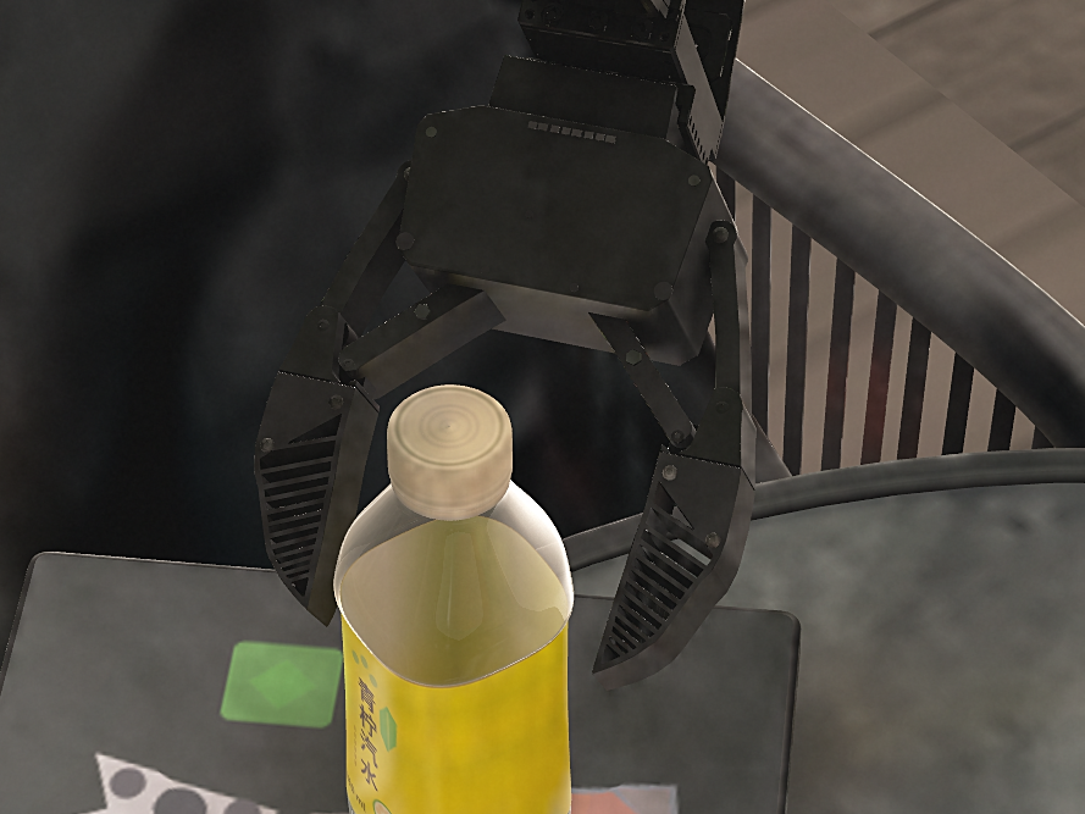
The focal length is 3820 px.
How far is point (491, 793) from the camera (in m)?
1.010
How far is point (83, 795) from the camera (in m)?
1.088
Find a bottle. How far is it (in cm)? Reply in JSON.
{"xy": [413, 692], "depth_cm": 97.6}
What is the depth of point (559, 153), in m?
1.002
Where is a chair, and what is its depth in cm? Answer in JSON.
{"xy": [883, 226], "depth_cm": 129.3}
